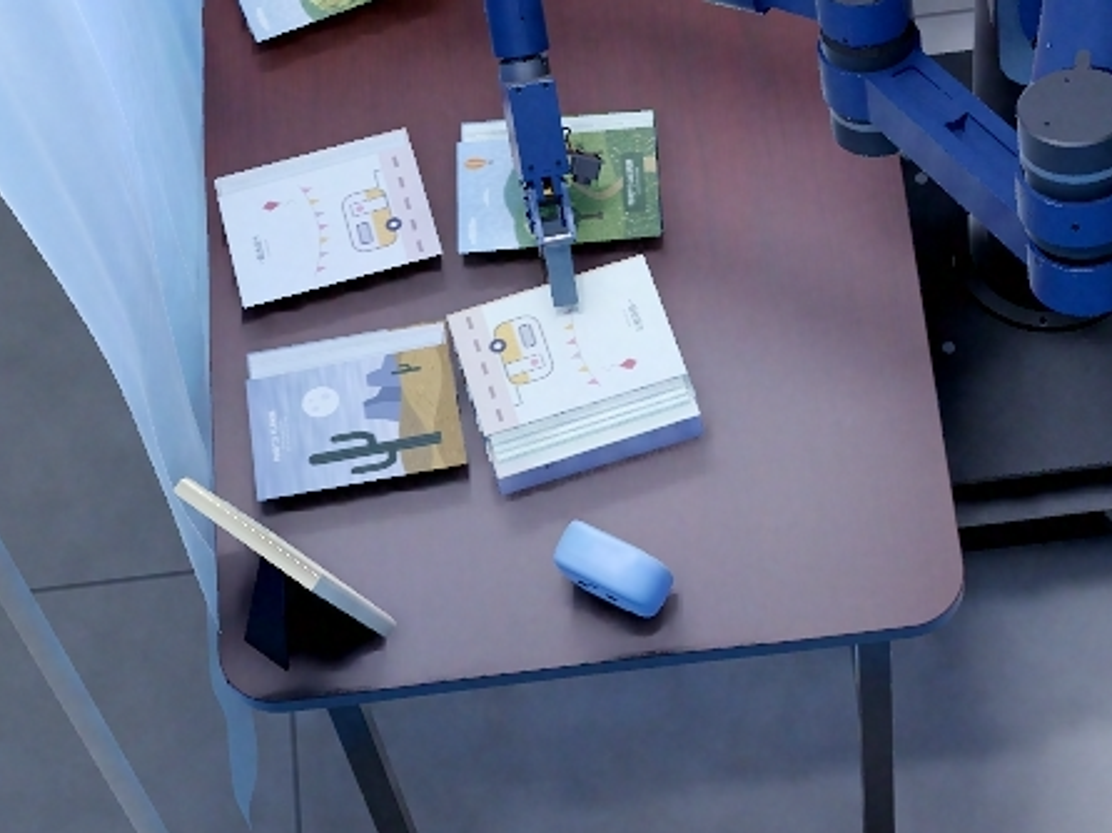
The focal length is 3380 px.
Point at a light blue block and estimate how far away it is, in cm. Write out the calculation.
Position in the image: (619, 567)
Edges: (558, 542), (665, 595)
Size in pixels = √((665 - 558)² + (595 - 542)²) = 119 px
Physical size ≈ 9.8 cm
Depth = focal length × physical size / size in pixels = 3380 × 9.8 / 119 = 278.4 cm
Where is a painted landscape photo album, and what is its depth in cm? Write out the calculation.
Position in the image: (312, 417)
Edges: (249, 427), (456, 391)
Size in pixels = √((456 - 249)² + (427 - 391)²) = 210 px
Physical size ≈ 17.8 cm
Depth = focal length × physical size / size in pixels = 3380 × 17.8 / 210 = 286.5 cm
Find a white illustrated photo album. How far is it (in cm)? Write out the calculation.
Position in the image: (280, 255)
Edges: (229, 243), (423, 190)
Size in pixels = √((423 - 229)² + (243 - 190)²) = 201 px
Physical size ≈ 17.6 cm
Depth = focal length × physical size / size in pixels = 3380 × 17.6 / 201 = 296.0 cm
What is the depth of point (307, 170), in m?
3.01
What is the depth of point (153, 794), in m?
3.56
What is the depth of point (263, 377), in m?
2.91
